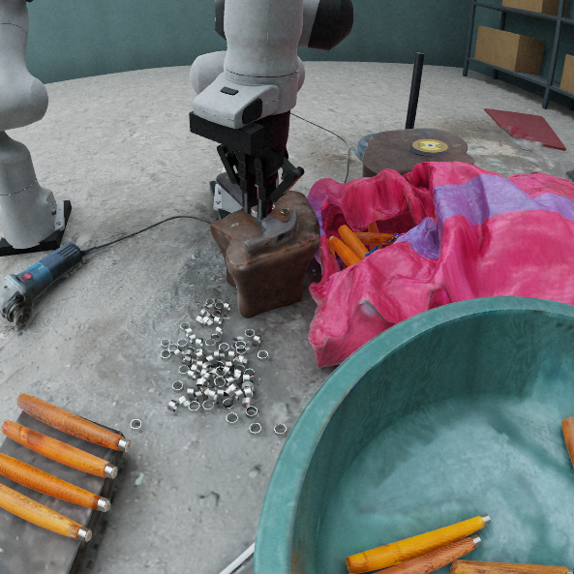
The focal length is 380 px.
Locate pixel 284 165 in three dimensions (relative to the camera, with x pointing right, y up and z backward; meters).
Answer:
(-0.003, 0.151, -0.458)

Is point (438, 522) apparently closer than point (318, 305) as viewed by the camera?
Yes

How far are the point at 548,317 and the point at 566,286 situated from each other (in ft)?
0.382

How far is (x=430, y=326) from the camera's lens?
45.5 centimetres

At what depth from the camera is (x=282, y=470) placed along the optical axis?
328 mm

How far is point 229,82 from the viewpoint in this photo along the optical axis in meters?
0.369

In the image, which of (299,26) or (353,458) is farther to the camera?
(353,458)

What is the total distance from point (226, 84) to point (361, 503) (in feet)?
1.758

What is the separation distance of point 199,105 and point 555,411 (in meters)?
0.693

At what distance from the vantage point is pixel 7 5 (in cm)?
52.8

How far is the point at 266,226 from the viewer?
611mm

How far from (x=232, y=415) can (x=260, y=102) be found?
42.9 cm

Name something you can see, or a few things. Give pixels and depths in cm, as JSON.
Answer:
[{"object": "wooden handle", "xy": [52, 447], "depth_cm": 38.9}, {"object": "blue angle grinder", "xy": [15, 304], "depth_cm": 60.9}]

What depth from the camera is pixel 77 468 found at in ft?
1.271

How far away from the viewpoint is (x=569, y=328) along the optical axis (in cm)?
46.2

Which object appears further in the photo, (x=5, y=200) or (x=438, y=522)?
(x=5, y=200)

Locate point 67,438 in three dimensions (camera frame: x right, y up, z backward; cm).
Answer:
(-28.2, -21.5, -42.9)

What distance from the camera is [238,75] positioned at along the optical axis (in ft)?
1.174
